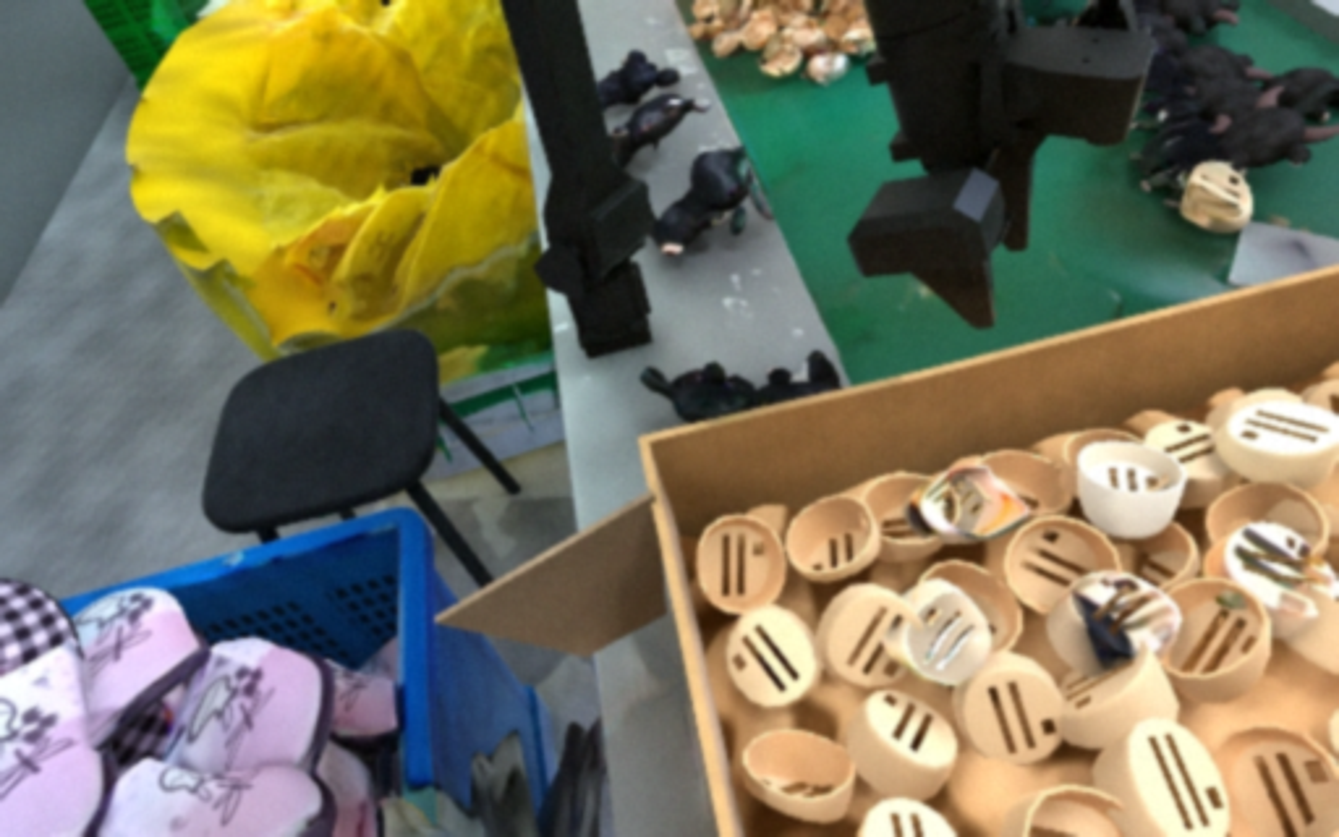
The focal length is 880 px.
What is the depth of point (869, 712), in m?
0.437
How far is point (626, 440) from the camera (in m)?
0.728
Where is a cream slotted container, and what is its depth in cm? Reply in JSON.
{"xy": [1306, 448], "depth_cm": 47.2}
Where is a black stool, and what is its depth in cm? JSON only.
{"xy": [270, 422], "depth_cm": 121.5}
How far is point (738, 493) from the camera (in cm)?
58.9
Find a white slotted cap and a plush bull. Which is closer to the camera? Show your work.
White slotted cap: at (1073, 618), depth ≈ 44.1 cm
Plush bull: at (1240, 147), depth ≈ 81.0 cm
Depths: 44.1 < 81.0
Closer: white slotted cap
